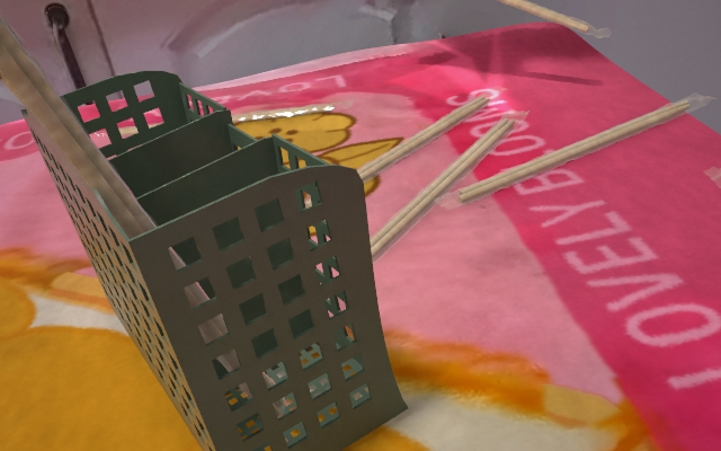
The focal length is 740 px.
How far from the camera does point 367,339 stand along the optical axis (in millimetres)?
286

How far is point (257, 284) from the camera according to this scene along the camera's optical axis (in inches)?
9.84

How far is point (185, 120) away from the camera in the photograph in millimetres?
404

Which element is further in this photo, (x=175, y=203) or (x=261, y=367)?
(x=175, y=203)

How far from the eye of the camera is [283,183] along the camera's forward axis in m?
0.241

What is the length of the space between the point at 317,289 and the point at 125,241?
0.232ft

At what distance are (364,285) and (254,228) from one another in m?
0.054

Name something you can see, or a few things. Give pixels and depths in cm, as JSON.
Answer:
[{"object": "dark green utensil basket", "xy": [263, 239], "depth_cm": 24.5}]

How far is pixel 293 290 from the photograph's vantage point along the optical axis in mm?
341

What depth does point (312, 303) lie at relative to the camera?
0.266m

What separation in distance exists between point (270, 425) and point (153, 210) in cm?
9.5

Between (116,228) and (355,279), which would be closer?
(116,228)

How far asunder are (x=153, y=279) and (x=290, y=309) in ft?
0.172

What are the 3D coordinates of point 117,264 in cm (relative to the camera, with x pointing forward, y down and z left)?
(27.7, 1.5, 9.1)

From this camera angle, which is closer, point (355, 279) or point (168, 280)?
point (168, 280)

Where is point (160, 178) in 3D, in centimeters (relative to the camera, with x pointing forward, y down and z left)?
(34.2, -2.2, 9.3)

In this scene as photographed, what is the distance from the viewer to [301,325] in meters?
0.351

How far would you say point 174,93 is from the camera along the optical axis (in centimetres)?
39.6
